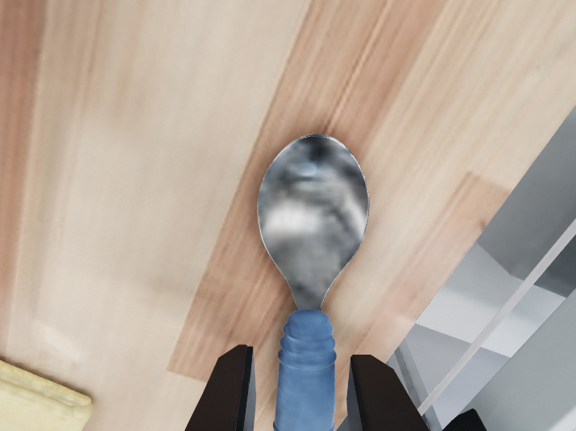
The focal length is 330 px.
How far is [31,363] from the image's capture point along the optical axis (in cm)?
13.1

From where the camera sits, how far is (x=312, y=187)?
95mm

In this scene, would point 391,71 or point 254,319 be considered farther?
point 254,319

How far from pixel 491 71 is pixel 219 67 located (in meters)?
0.072

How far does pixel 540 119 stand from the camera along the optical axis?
90 mm

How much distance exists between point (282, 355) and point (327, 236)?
0.139 ft

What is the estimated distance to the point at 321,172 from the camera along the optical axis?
0.299 ft

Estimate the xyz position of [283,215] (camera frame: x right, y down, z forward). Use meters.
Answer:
(-0.001, 0.000, 0.100)

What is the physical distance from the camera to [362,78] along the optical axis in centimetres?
8.7

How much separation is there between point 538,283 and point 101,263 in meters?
0.381

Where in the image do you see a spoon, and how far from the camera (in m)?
(318,202), 0.098 m

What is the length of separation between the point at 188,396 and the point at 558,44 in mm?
171

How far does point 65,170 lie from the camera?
3.88 inches

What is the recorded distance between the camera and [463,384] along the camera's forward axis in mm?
849

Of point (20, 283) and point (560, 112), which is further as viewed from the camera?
point (20, 283)

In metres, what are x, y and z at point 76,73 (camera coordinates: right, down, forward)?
(-0.056, -0.038, 0.088)

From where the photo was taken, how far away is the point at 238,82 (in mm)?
88
